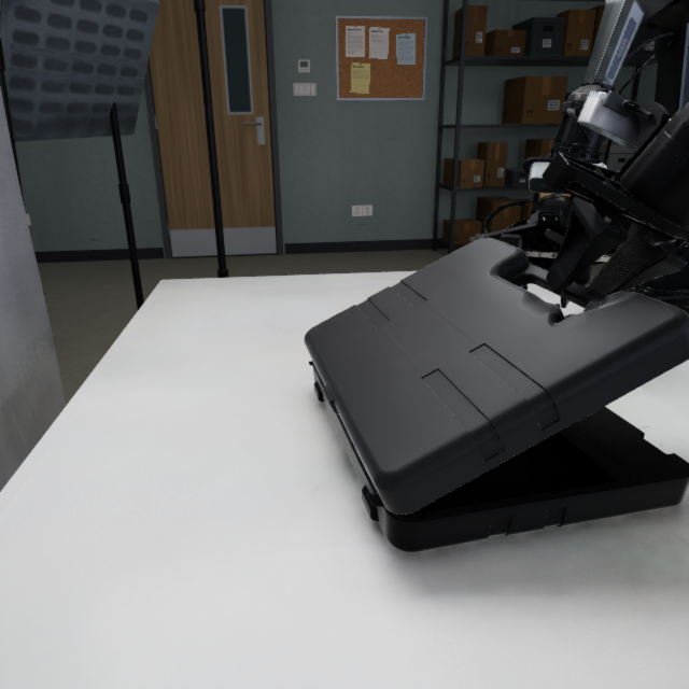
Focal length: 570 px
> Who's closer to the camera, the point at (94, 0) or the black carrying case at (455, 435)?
The black carrying case at (455, 435)
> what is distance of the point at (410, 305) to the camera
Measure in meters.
0.504 meters
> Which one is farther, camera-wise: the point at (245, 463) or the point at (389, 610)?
The point at (245, 463)
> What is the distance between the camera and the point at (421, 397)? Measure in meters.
0.374 meters
